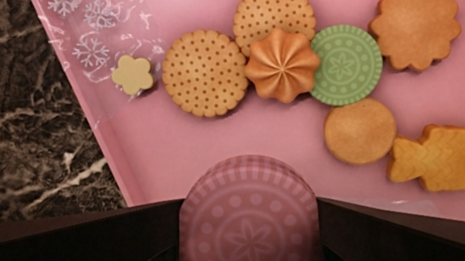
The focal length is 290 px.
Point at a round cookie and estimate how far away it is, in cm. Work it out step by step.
Position in the image: (191, 58)
Edge pixels: (178, 38), (233, 107)
Size in the image = √((233 − 178)² + (107 − 38)²) = 88 px
Physical size ≈ 4.5 cm
Distance = focal length × physical size / size in the image = 290 × 4.5 / 88 = 14.8 cm
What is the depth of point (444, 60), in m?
0.152
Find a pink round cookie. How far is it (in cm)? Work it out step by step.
Position in the image: (274, 239)
Edge pixels: (179, 234), (319, 234)
Size in the image = 319 − 179 = 140 px
Physical size ≈ 3.6 cm
Distance = focal length × physical size / size in the image = 290 × 3.6 / 140 = 7.5 cm
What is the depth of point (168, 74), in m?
0.152
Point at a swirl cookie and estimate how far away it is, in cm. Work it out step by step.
Position in the image: (287, 54)
Edge pixels: (250, 58), (314, 72)
Size in the image = √((314 − 250)² + (72 − 58)²) = 66 px
Physical size ≈ 3.2 cm
Distance = focal length × physical size / size in the image = 290 × 3.2 / 66 = 14.1 cm
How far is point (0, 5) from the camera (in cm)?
16.6
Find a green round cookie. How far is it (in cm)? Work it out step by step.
Position in the image: (340, 72)
Edge pixels: (344, 105), (347, 24)
Size in the image = √((347 − 344)² + (105 − 24)²) = 81 px
Physical size ≈ 4.0 cm
Distance = focal length × physical size / size in the image = 290 × 4.0 / 81 = 14.3 cm
